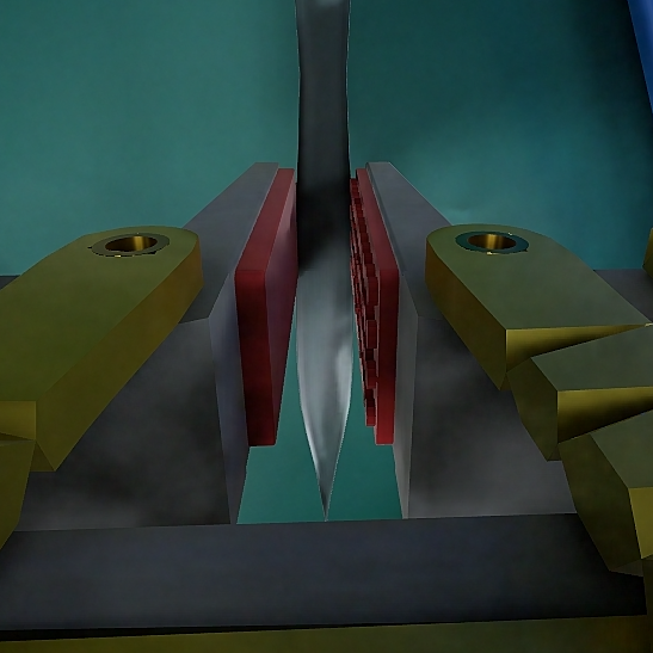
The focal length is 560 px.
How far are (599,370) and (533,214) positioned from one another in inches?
6.29

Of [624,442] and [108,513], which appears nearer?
[624,442]

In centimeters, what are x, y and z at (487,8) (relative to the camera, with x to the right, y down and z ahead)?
(4.5, -8.8, 14.8)

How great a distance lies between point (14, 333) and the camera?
0.032 metres

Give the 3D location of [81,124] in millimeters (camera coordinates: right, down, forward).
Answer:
(-70, -59, 164)

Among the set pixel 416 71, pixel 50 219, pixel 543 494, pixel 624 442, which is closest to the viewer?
pixel 624 442

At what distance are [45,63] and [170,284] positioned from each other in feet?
0.496

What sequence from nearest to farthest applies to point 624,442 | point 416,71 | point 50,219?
point 624,442
point 416,71
point 50,219

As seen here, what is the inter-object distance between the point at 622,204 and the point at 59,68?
0.172 metres

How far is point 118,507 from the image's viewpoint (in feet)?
0.170

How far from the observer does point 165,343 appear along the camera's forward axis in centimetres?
4.4

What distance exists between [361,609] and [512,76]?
165 mm

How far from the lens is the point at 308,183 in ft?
0.345

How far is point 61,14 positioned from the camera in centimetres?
15.1

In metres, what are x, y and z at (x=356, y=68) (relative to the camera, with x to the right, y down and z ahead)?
(0.009, -0.073, 0.155)

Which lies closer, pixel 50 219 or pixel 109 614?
pixel 109 614

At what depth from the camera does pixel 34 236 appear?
0.179 m

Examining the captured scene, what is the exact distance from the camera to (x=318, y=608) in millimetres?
23

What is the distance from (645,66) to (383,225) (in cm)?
10.4

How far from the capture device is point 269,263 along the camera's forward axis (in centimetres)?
6.0

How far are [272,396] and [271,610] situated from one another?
0.133ft

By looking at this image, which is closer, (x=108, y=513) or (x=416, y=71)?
(x=108, y=513)

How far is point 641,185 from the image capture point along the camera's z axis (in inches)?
6.66
